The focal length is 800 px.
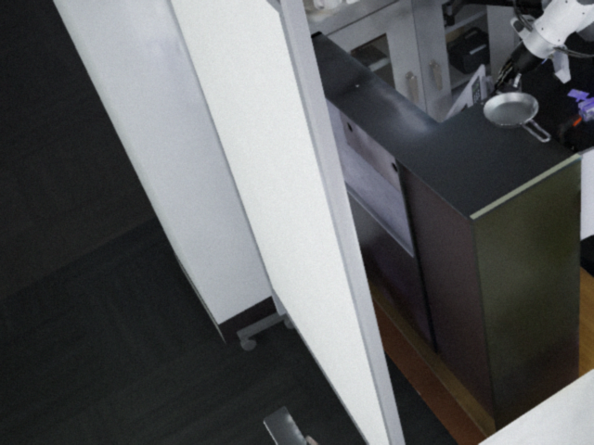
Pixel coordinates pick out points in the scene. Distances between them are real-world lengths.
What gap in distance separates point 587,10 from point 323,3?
3.556 feet

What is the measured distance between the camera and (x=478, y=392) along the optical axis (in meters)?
2.272

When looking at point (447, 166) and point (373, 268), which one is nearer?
point (447, 166)

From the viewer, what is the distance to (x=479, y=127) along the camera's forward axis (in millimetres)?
1872

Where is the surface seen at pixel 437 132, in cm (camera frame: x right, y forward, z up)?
(33.2, 189.6, 21.4)

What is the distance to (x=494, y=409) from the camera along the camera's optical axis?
2187mm

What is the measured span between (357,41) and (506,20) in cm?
66.9

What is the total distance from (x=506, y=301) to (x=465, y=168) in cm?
35.1

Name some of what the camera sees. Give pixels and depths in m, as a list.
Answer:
- silver frying pan (503, 109): 1.892 m

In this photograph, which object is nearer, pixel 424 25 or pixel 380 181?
pixel 380 181

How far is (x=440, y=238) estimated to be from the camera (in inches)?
75.79

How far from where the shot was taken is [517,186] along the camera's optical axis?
170.9cm

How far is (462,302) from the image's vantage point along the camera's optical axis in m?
2.011

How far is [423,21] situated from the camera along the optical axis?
2895 mm

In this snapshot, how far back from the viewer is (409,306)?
2.460 m

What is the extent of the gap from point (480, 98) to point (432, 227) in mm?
399

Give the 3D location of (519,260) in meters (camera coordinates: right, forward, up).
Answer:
(0.507, 1.831, -0.086)

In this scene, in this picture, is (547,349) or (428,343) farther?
(428,343)
